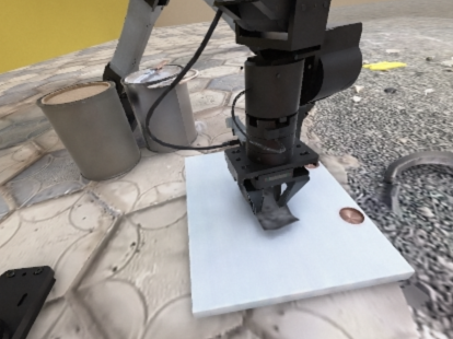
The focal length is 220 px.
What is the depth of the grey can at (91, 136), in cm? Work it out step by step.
Physical size ≈ 16.3 cm
Opposite edges: (78, 100), (107, 179)
Apparent size = √((107 − 78)² + (179 − 100)²) = 84 px
Depth = focal length × physical size ÷ apparent size = 220 × 16.3 ÷ 84 = 42.7 cm
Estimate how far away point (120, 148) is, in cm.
46.1
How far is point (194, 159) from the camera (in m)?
0.464
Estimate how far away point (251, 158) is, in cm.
26.5
